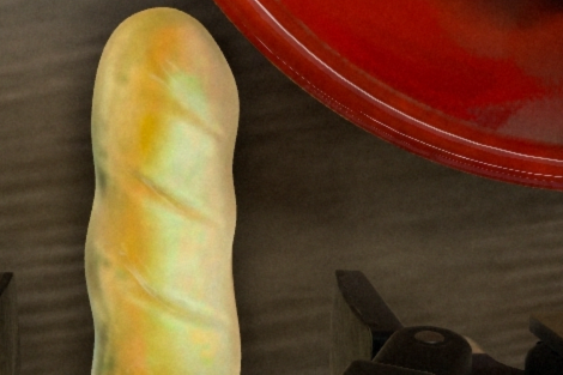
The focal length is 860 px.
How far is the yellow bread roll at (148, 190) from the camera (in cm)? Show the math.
Real span ≈ 2.8 cm
Opposite edges: (94, 191), (234, 190)
Span in the image = √((234 − 94)² + (191 − 190)²) = 140 px
Distance = focal length × real span ÷ span in the image = 860 × 2.8 ÷ 140 = 17.2 cm
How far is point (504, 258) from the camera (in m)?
0.190
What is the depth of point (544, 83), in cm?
15.4
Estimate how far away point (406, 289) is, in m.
0.191
